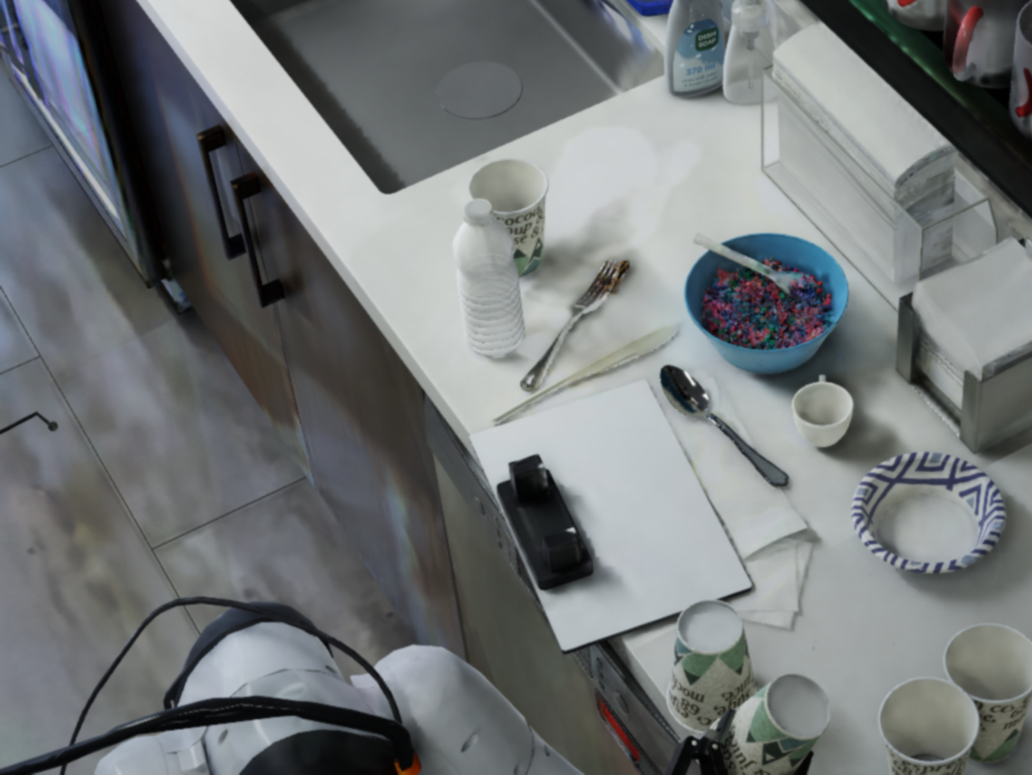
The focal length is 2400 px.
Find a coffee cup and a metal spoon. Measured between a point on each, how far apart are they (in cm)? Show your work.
Coffee cup: at (942, 719), depth ≈ 217.6 cm
Metal spoon: at (673, 380), depth ≈ 254.0 cm
Difference in the image plane ≈ 37.9 cm
Depth difference = 254.0 - 217.6 = 36.4 cm
Distance = sqrt(difference in the image plane^2 + depth difference^2) = sqrt(37.9^2 + 36.4^2) = 52.5 cm
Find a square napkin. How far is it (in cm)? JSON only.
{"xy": [987, 307], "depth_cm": 243.3}
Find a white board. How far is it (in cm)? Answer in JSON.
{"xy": [621, 437], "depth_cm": 250.6}
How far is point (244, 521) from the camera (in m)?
3.590
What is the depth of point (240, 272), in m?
3.322
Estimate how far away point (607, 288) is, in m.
2.655
